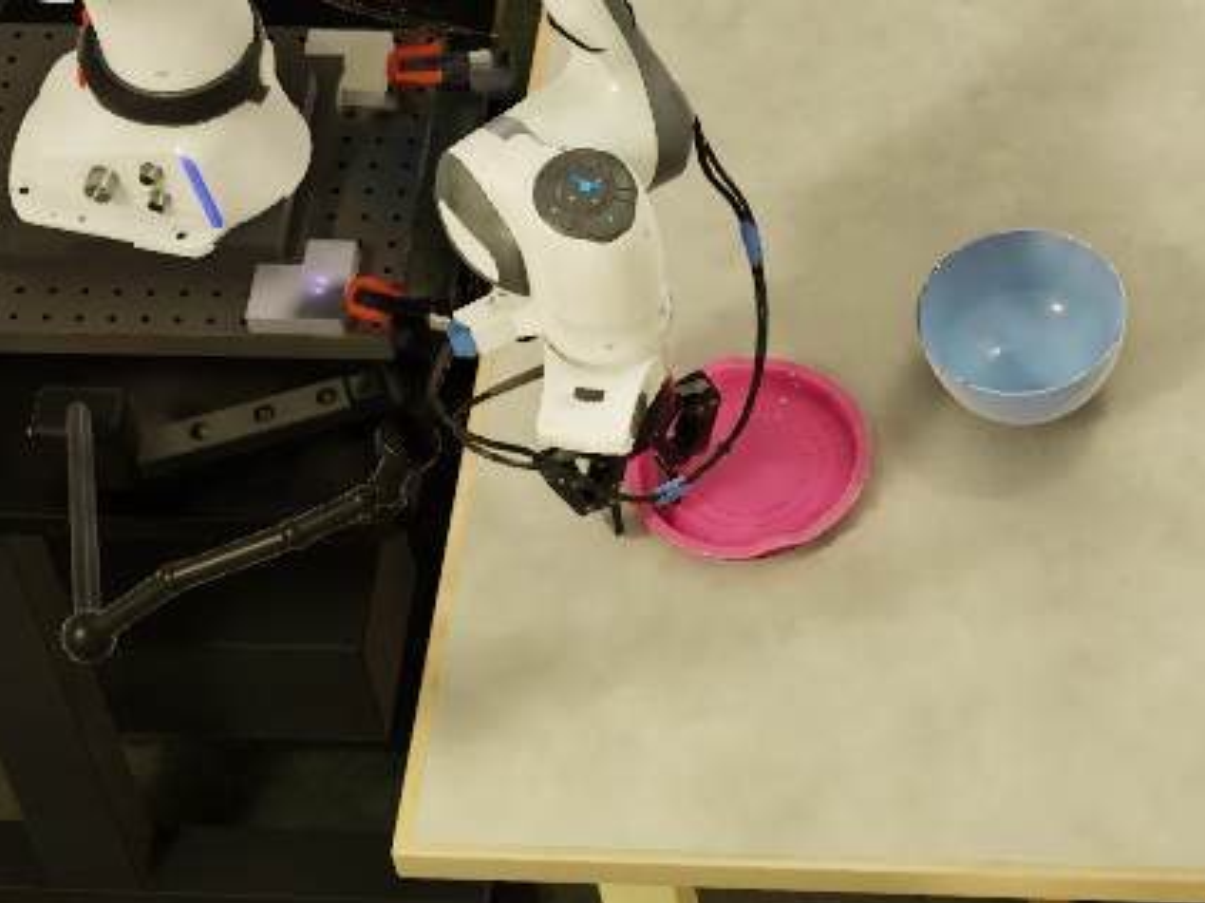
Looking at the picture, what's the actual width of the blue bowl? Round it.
15 centimetres.
